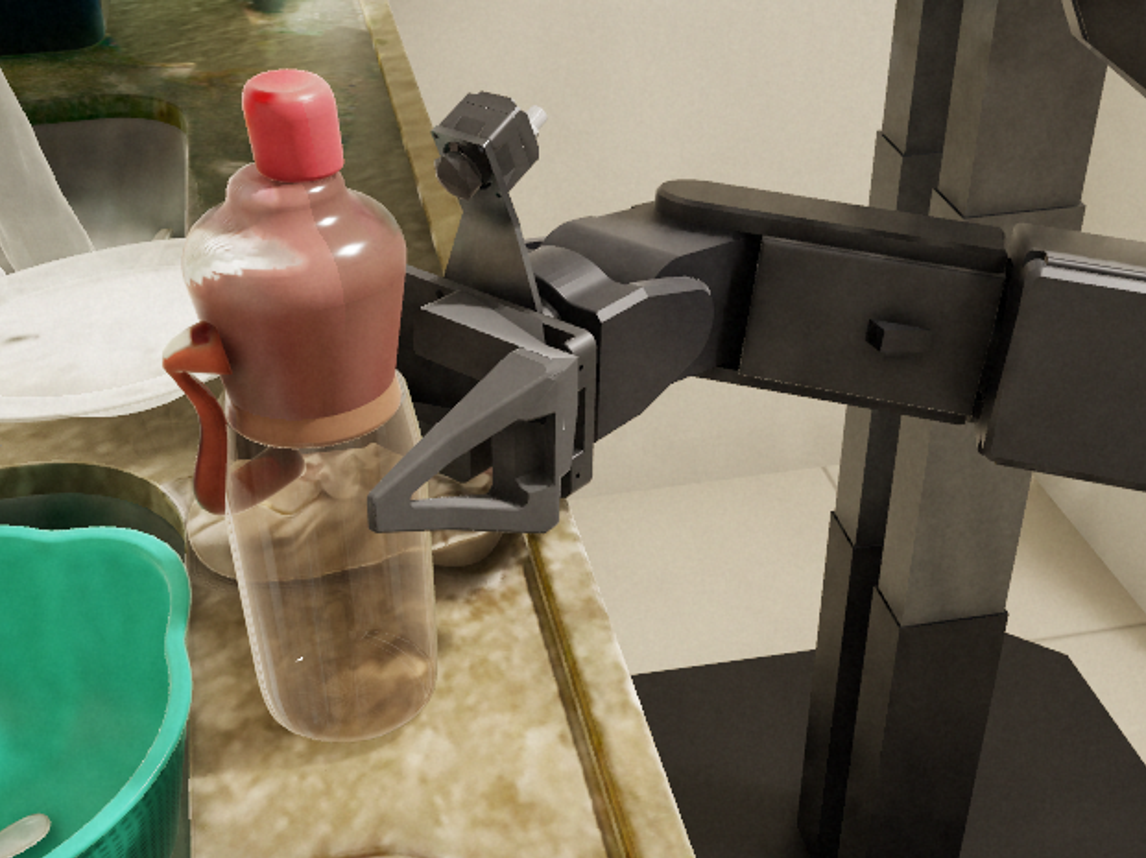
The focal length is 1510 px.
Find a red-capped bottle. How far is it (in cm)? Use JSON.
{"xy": [262, 307], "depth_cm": 45.4}
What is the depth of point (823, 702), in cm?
124.0
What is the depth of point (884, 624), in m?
1.074
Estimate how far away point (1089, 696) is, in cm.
149.0
